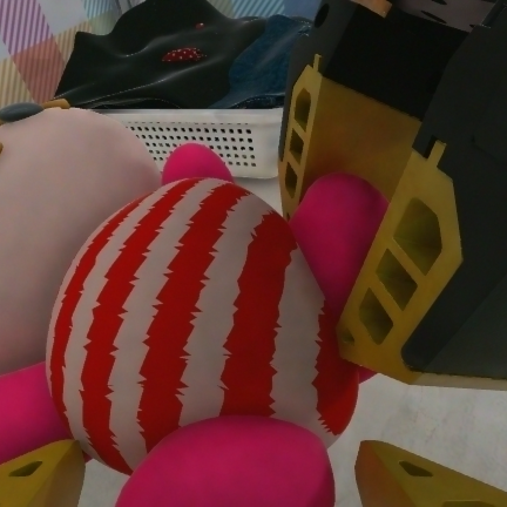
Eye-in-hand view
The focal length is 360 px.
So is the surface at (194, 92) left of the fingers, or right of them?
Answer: left
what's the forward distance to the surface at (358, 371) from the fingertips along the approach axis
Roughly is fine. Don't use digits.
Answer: two centimetres
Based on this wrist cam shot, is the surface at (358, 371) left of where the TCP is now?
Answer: no
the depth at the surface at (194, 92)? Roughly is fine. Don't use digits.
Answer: forty-three centimetres
